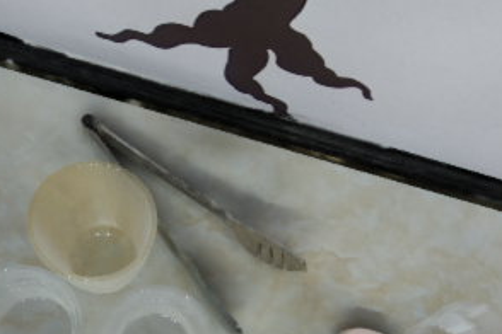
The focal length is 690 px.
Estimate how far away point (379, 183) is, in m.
0.67
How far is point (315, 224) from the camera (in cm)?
64.4
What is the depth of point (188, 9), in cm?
56.8
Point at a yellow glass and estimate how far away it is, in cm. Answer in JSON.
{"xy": [118, 217], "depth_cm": 56.3}
